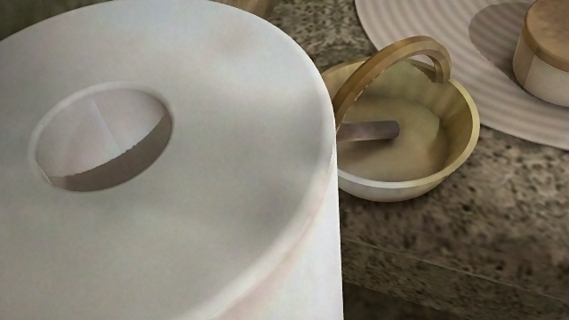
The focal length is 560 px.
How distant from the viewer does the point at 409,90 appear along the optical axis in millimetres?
380

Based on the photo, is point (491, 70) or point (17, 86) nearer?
point (17, 86)

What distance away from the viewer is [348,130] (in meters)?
0.336

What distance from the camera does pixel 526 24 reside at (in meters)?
0.361

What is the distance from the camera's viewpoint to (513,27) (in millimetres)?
421

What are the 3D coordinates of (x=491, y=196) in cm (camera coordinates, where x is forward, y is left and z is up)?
(33.5, -12.3, -2.2)

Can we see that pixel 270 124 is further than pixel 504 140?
No

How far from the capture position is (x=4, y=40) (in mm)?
196

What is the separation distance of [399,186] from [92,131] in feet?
0.585

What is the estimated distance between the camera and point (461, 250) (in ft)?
1.065

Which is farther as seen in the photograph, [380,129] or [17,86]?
[380,129]

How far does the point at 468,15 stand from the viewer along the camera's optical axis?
1.425 feet

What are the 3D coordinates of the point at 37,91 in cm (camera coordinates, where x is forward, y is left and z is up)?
(17.8, 7.8, 2.2)

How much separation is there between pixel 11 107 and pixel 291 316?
107 millimetres

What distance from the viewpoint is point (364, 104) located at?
0.385 metres

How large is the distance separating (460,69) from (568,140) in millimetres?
89

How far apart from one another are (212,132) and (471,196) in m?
0.223
